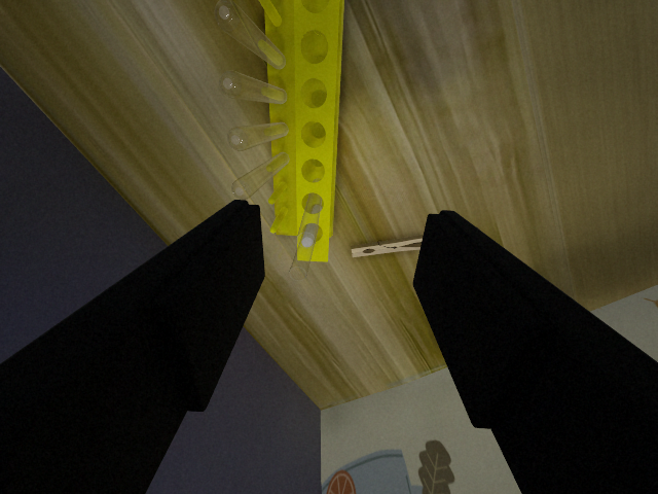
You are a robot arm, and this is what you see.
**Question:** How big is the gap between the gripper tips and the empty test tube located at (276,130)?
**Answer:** approximately 21.0 centimetres

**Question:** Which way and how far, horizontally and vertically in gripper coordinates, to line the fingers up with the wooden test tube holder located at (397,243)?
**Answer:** 8.2 centimetres right, 12.9 centimetres down

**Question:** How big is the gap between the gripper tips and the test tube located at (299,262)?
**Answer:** approximately 15.2 centimetres

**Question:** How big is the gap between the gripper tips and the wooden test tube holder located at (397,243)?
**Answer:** approximately 30.8 centimetres

